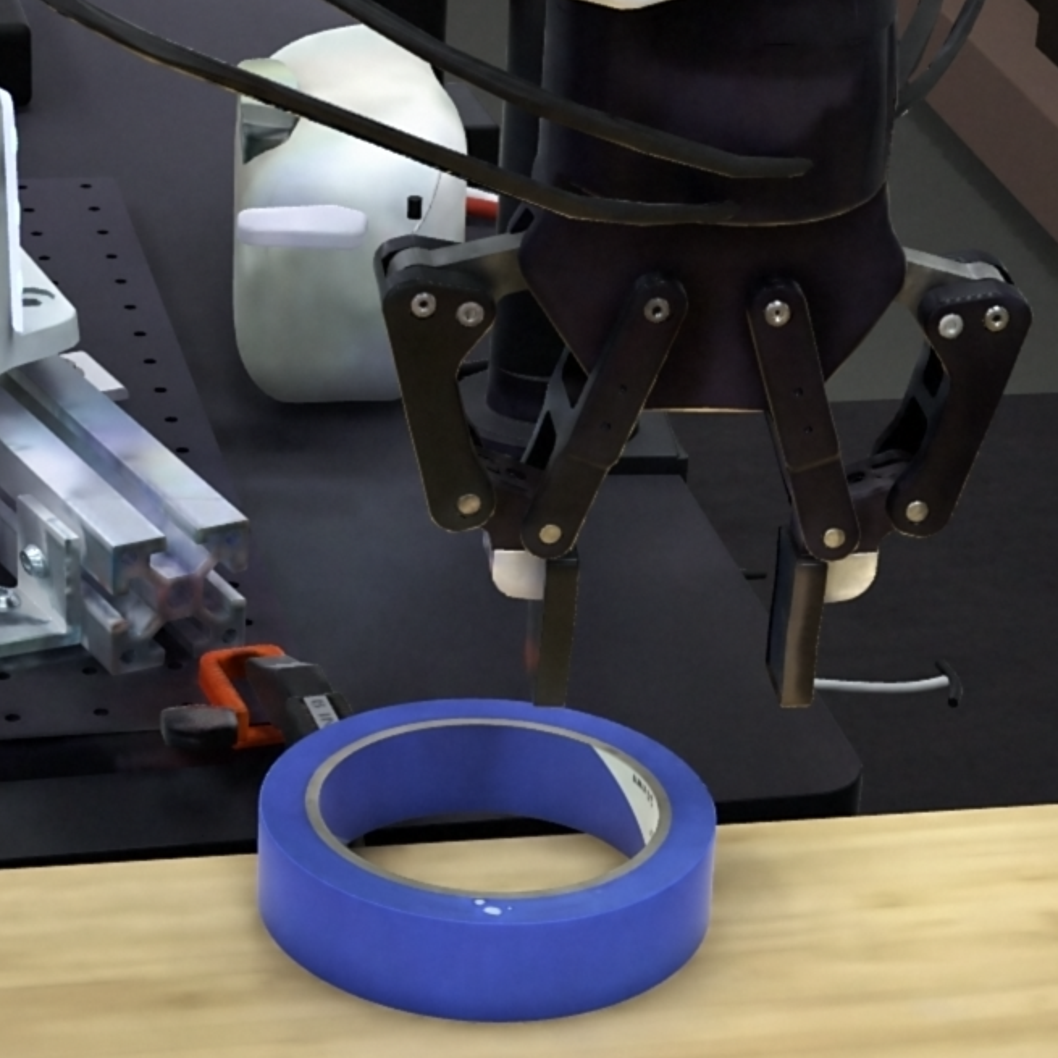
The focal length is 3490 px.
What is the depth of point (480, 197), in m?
1.43
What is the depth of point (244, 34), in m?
1.63
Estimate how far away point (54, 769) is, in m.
1.00
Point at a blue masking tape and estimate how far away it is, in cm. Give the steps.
Location: (625, 916)
Endpoints: (258, 860), (713, 860)
Apparent size = 713 − 258 = 455 px
Real size ≈ 10.0 cm
Depth = focal length × real size / apparent size = 3490 × 10.0 / 455 = 76.7 cm
